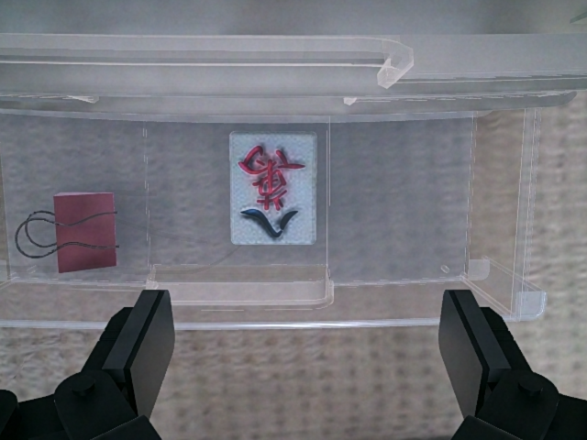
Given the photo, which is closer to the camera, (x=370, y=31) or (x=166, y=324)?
(x=370, y=31)

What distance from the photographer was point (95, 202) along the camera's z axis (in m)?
0.213

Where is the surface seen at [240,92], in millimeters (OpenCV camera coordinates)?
(-10, -24, 100)

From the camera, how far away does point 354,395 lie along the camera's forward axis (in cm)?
24.6

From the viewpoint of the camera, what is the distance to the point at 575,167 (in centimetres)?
23.0

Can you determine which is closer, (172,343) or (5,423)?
(5,423)

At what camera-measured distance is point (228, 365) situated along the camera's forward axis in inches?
9.59

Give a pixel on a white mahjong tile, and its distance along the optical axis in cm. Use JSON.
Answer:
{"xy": [281, 189], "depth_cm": 19.8}

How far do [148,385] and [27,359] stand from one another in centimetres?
13.5

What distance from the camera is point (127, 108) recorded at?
0.522 ft

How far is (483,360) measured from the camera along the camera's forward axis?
0.410 ft

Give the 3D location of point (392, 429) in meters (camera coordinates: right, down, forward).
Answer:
(0.046, 0.098, 0.250)

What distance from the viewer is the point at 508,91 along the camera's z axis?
0.330ft

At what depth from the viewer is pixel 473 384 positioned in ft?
0.424

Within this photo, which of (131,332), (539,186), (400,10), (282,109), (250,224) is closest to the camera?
(400,10)

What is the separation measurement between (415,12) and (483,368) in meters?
0.104

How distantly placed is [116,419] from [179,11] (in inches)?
3.73

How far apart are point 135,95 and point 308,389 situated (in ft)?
0.589
